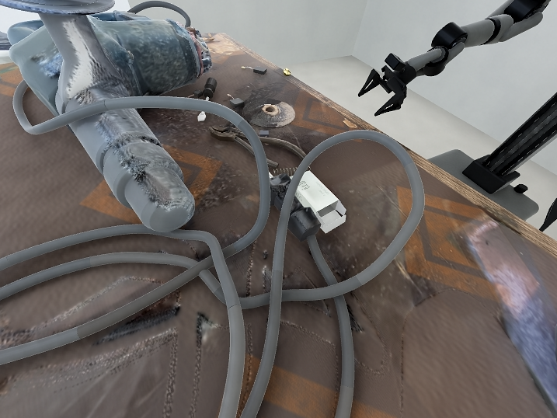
line length the grey power cord seen at (275, 192) to the abrasive disc seen at (257, 115) (cm): 17.8
more distant: the abrasive disc seen at (257, 115) or the grey power cord seen at (275, 192): abrasive disc
proximity winner the spot at pixel (263, 99) vs the pliers seen at (228, 135): pliers seen at (228, 135)
